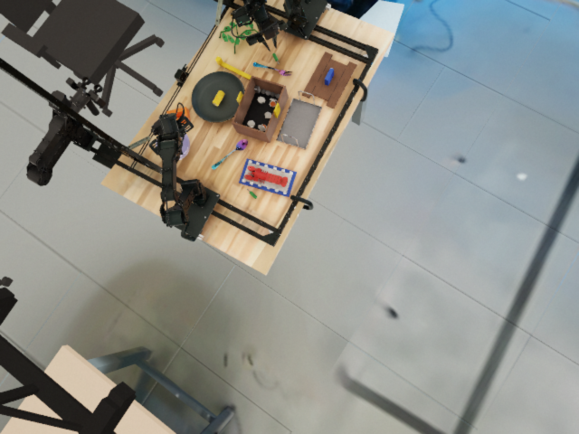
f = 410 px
Q: How much length does the blue white rectangular tray at 281,172 have (feet)? Number only.
A: 0.8
Q: Estimate the distance between the camera and the box. In feet, please. Number only.
A: 6.0
Q: Measure the straight-line distance from the blue white rectangular tray at 281,172 to the brown wooden board at 330,70. In feet, please. Number only.
A: 1.6
Q: Before I pick it up, is the blue white rectangular tray at 281,172 wider than 0.9 feet?
A: nope
Q: Edge to edge, how wide is the box (feet)? Number only.
A: 0.7
